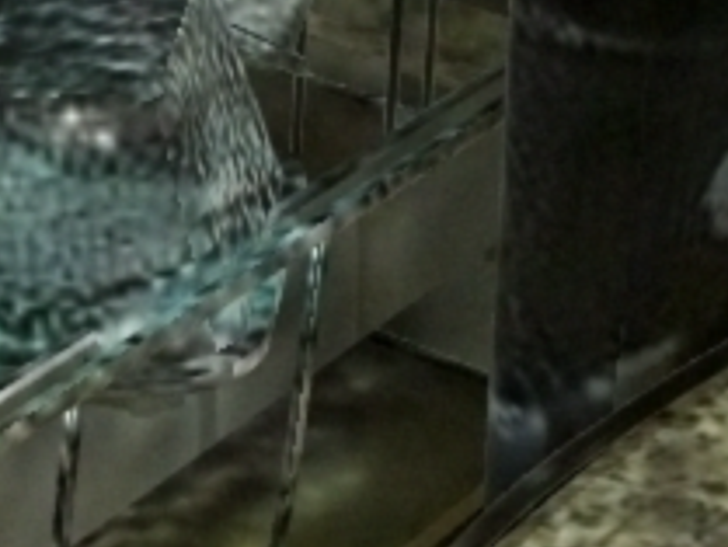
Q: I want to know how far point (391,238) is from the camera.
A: I'd say 876 millimeters.
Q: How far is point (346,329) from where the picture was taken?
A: Estimated at 871 millimeters.
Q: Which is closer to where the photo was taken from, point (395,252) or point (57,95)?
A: Looks like point (57,95).
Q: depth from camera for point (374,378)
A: I'd estimate 932 millimeters.
